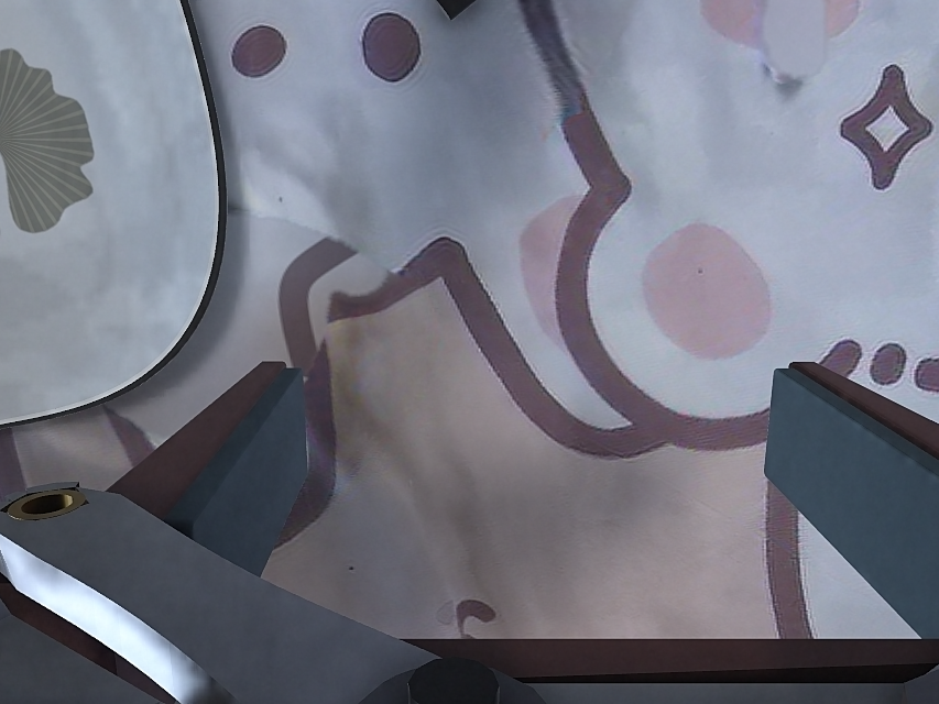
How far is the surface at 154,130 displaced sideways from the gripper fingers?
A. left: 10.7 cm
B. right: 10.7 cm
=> A
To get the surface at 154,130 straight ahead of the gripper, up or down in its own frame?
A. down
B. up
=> B
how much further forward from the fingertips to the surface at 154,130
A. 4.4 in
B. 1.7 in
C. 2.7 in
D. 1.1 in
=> A
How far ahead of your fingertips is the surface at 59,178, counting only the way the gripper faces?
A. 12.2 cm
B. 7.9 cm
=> A
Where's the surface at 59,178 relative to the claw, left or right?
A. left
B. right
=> A
